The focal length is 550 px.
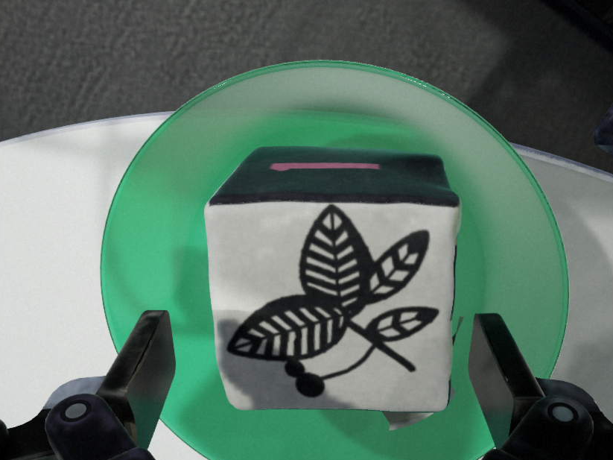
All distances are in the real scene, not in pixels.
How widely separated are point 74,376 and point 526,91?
0.851m

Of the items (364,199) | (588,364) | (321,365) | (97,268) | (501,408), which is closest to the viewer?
(501,408)

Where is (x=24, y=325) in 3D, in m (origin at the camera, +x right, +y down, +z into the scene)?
(-0.149, 0.051, 0.298)

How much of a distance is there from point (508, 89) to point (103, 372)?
83.1 centimetres

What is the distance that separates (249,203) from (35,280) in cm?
17.9

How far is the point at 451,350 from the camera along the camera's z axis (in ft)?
0.589

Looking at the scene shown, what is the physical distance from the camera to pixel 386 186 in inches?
6.75

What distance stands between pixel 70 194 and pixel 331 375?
0.167 meters

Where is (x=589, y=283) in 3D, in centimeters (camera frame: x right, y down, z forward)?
(13.0, 2.5, 24.9)

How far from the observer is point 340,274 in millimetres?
169

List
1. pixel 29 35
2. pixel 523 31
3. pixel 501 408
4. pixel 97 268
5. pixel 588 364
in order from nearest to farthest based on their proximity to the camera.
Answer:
pixel 501 408, pixel 588 364, pixel 97 268, pixel 523 31, pixel 29 35

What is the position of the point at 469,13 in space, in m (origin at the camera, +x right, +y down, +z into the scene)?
(0.267, -0.354, 0.903)

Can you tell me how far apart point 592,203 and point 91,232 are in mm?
236

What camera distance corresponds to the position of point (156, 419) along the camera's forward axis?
0.470ft

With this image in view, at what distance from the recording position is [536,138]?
93.8 centimetres

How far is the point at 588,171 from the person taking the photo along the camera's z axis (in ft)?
0.777

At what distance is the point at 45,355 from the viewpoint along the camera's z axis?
30.1 cm

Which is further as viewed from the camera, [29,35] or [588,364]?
[29,35]

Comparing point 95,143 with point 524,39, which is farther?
point 524,39

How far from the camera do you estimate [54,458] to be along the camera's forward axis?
110mm

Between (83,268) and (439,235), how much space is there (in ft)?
0.643

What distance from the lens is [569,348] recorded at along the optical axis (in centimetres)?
25.8

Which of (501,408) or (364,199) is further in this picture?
(364,199)
